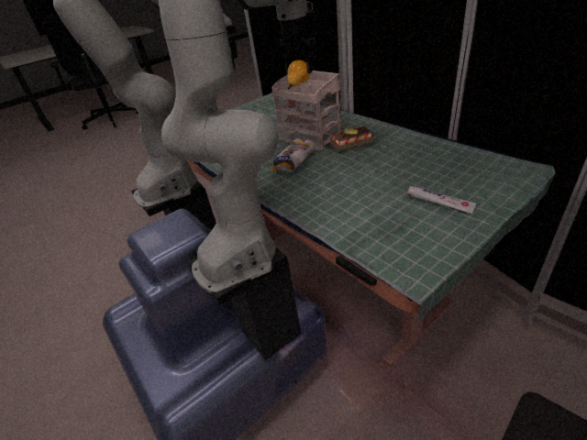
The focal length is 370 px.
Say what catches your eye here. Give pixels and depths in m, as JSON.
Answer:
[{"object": "yellow pear", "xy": [295, 78], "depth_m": 1.194}, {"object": "gold snack package", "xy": [359, 139], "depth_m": 1.381}, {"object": "white toothpaste tube", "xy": [458, 203], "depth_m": 1.035}]

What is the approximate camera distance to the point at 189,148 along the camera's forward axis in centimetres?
74.6

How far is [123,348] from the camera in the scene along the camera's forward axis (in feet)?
4.06

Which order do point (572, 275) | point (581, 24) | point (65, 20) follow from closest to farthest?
point (65, 20) < point (581, 24) < point (572, 275)

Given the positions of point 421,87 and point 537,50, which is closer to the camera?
point 537,50

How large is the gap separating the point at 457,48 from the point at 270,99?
946mm

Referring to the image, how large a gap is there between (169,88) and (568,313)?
1.57m

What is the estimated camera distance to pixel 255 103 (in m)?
1.93

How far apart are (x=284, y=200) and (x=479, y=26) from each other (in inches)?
34.91

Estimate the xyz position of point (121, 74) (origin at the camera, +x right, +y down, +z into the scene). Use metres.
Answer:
(-0.495, -0.418, 1.056)

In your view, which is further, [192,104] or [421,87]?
[421,87]

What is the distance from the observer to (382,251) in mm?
939

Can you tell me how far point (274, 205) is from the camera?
1.16 metres

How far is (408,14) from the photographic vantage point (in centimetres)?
139.1

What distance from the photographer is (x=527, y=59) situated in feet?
3.75

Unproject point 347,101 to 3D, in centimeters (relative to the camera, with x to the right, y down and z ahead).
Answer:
(26.0, -57.6, 177.7)

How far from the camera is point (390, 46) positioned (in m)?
1.50

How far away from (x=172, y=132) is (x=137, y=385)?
2.702ft
